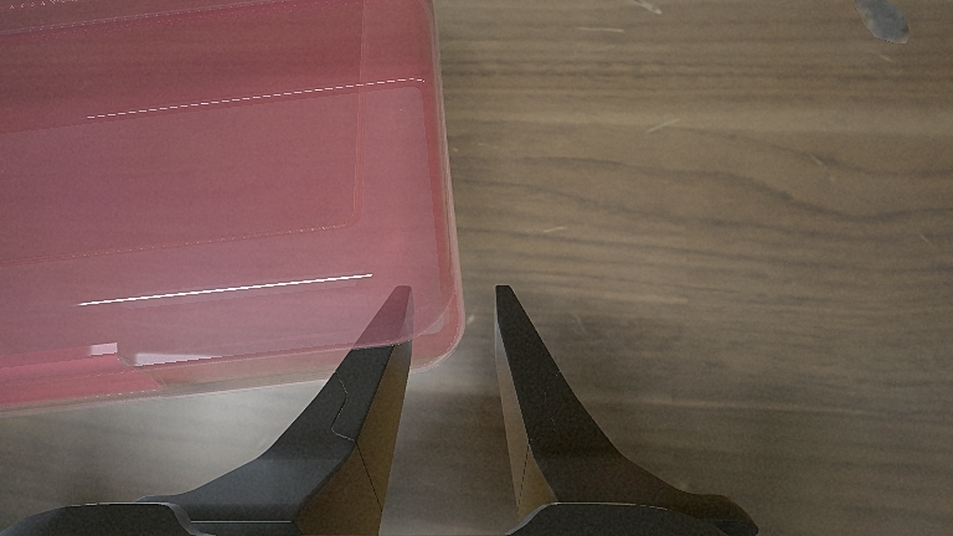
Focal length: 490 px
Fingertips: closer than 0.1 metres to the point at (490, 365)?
Yes.
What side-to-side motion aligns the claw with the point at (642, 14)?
0.074 metres to the right.
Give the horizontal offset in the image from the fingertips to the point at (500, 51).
0.016 metres to the right.
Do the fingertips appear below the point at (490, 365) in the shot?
No.
